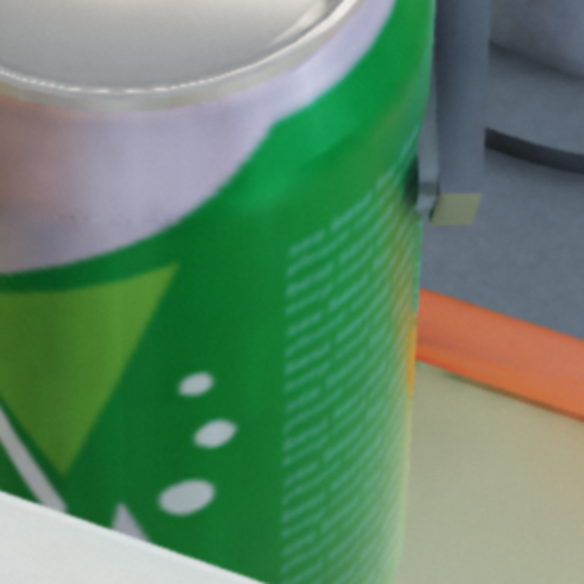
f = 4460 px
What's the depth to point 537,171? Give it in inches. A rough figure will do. around 57 inches
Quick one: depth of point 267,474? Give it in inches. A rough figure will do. around 18 inches
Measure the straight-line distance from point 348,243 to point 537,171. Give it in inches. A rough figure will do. around 40 inches
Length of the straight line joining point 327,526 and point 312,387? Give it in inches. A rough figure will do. around 1 inch
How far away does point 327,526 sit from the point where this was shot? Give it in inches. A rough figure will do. around 19 inches
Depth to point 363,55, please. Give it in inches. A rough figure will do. around 17 inches
